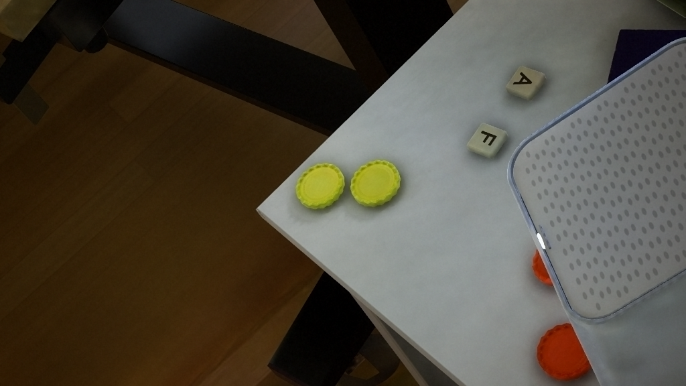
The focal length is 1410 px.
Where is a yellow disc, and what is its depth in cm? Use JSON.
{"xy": [315, 183], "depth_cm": 89.9}
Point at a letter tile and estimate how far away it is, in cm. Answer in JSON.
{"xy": [526, 79], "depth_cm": 88.2}
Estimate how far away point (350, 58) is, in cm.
136.3
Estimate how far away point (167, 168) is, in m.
1.829
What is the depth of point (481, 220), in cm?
84.3
